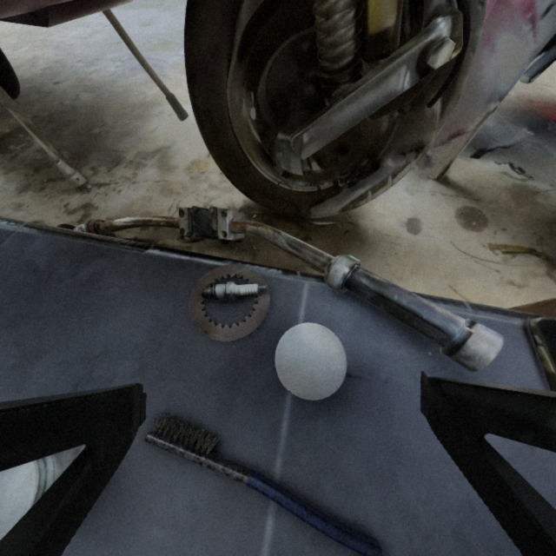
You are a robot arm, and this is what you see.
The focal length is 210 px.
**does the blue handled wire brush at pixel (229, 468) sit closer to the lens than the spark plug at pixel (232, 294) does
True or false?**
true

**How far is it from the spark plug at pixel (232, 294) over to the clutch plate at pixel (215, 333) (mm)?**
47

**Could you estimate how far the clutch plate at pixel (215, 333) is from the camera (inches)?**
9.1

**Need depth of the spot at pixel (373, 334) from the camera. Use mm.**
230

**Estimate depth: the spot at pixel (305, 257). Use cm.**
25.2

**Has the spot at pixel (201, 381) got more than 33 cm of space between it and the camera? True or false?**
false

